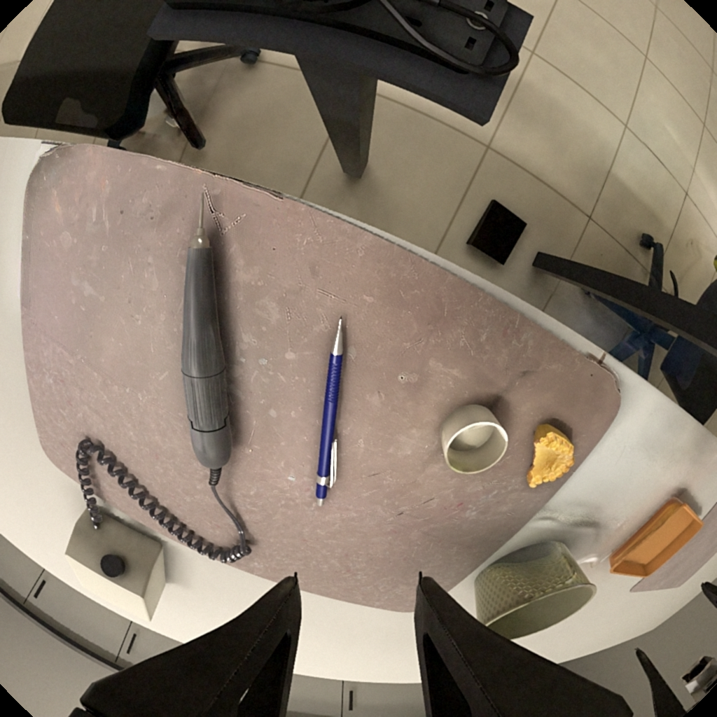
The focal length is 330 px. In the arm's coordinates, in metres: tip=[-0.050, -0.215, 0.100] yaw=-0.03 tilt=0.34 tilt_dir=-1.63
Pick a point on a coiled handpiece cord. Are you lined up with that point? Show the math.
Coiled handpiece cord: at (87, 482)
Where the gripper would land: (360, 386)
Error right in the image ~ -0.287 m
Error up in the image ~ -0.119 m
Image right, in the arm's axes = (cos(yaw), sin(yaw)) = (cos(-0.03), sin(-0.03)) = (1.000, -0.030)
Image up, in the arm's axes = (-sin(yaw), cos(yaw)) = (0.030, 1.000)
Move = error right * image right + error up * image up = -0.287 * (1.000, -0.030) + (-0.119) * (0.030, 1.000) = (-0.291, -0.110) m
New position = tip + move = (-0.050, -0.215) + (-0.291, -0.110) = (-0.341, -0.325) m
Length of the move = sqrt((-0.291)**2 + (-0.110)**2) = 0.311 m
Lined up (within 0.02 m)? 0.311 >= 0.02, so no
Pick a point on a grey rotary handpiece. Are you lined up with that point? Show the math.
Grey rotary handpiece: at (210, 357)
Where the gripper would land: (360, 386)
Error right in the image ~ -0.089 m
Error up in the image ~ 0.029 m
Image right, in the arm's axes = (cos(yaw), sin(yaw)) = (cos(-0.03), sin(-0.03)) = (1.000, -0.030)
Image up, in the arm's axes = (-sin(yaw), cos(yaw)) = (0.030, 1.000)
Move = error right * image right + error up * image up = -0.089 * (1.000, -0.030) + 0.029 * (0.030, 1.000) = (-0.088, 0.032) m
New position = tip + move = (-0.050, -0.215) + (-0.088, 0.032) = (-0.138, -0.183) m
Length of the move = sqrt((-0.088)**2 + 0.032**2) = 0.094 m
Lined up (within 0.02 m)? 0.094 >= 0.02, so no
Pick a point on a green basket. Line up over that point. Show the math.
Green basket: at (533, 587)
Where the gripper would land: (360, 386)
Error right in the image ~ 0.176 m
Error up in the image ~ -0.210 m
Image right, in the arm's axes = (cos(yaw), sin(yaw)) = (cos(-0.03), sin(-0.03)) = (1.000, -0.030)
Image up, in the arm's axes = (-sin(yaw), cos(yaw)) = (0.030, 1.000)
Move = error right * image right + error up * image up = 0.176 * (1.000, -0.030) + (-0.210) * (0.030, 1.000) = (0.170, -0.215) m
New position = tip + move = (-0.050, -0.215) + (0.170, -0.215) = (0.120, -0.430) m
Length of the move = sqrt(0.170**2 + (-0.215)**2) = 0.274 m
Lined up before moving (within 0.02 m)? 0.274 >= 0.02, so no
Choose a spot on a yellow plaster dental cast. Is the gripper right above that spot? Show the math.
Yellow plaster dental cast: at (556, 445)
Where the gripper would land: (360, 386)
Error right in the image ~ 0.147 m
Error up in the image ~ -0.043 m
Image right, in the arm's axes = (cos(yaw), sin(yaw)) = (cos(-0.03), sin(-0.03)) = (1.000, -0.030)
Image up, in the arm's axes = (-sin(yaw), cos(yaw)) = (0.030, 1.000)
Move = error right * image right + error up * image up = 0.147 * (1.000, -0.030) + (-0.043) * (0.030, 1.000) = (0.146, -0.047) m
New position = tip + move = (-0.050, -0.215) + (0.146, -0.047) = (0.096, -0.262) m
Length of the move = sqrt(0.146**2 + (-0.047)**2) = 0.153 m
Lined up (within 0.02 m)? 0.153 >= 0.02, so no
